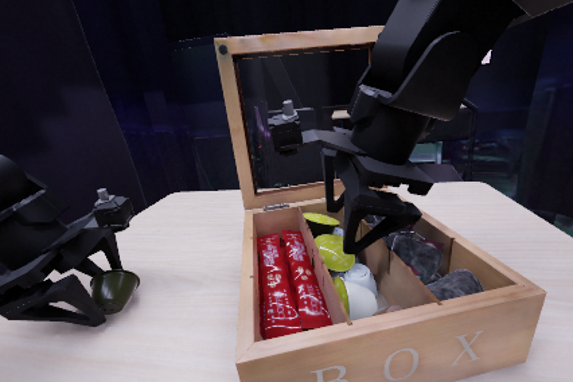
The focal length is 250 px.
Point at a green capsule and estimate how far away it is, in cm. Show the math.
Location: (110, 297)
Opposite edges: (115, 269), (115, 313)
Size in pixels = 313 - 269 = 44 px
Real size ≈ 5.1 cm
Depth = focal length * real size / size in pixels = 250 * 5.1 / 44 = 29.0 cm
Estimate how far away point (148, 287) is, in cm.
34.7
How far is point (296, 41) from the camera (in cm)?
32.2
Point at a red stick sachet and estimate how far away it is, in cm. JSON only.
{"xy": [296, 250], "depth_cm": 32.0}
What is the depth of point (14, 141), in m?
0.90
